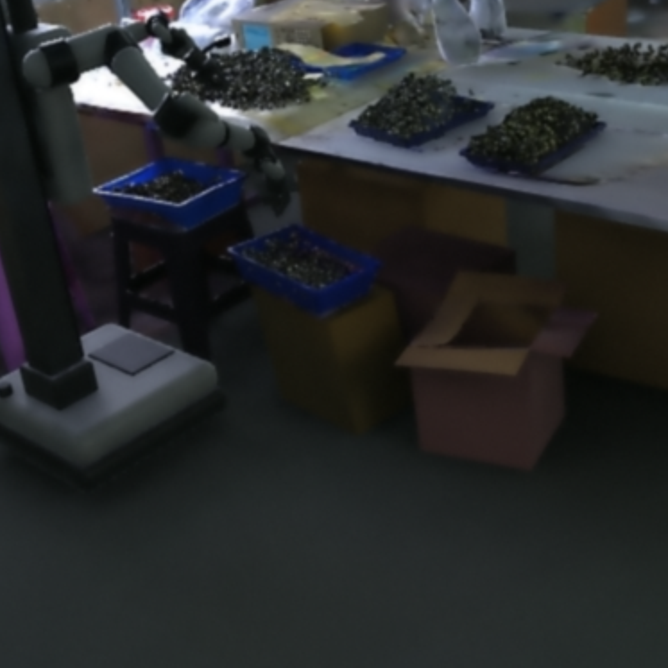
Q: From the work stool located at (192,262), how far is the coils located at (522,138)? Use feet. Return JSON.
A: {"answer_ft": 3.3}
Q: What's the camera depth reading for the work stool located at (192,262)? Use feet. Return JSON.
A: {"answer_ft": 10.6}
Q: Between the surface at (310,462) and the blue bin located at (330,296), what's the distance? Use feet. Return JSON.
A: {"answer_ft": 1.4}
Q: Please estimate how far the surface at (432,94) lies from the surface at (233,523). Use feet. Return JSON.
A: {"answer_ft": 3.9}
